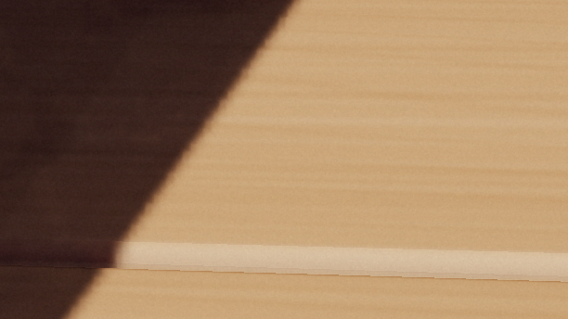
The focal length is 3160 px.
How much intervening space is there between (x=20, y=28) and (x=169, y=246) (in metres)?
0.084

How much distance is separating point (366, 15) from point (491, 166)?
0.059 meters

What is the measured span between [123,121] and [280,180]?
1.36 inches

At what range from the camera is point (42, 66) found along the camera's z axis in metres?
0.481

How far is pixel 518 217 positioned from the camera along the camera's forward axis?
416mm

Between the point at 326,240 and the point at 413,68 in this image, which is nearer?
the point at 326,240

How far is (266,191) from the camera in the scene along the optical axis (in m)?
0.433

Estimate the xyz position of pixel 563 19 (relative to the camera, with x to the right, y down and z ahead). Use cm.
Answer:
(4.2, -2.1, 47.1)

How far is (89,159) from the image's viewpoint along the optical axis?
0.450 m

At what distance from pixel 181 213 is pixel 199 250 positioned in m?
0.011

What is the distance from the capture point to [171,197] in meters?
0.435

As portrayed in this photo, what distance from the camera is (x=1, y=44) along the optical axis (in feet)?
1.611

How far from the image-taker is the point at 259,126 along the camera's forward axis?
17.79 inches

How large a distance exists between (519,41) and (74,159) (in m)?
0.069

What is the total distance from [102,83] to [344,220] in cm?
6.5

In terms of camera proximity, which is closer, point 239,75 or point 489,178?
point 489,178

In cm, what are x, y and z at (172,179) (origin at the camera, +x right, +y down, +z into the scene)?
(-1.6, 0.3, 44.0)

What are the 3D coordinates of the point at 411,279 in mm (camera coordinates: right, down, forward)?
(16, 15, 404)

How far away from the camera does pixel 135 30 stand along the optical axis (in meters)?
0.489

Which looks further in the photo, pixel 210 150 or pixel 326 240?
pixel 210 150

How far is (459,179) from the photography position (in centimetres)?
42.8
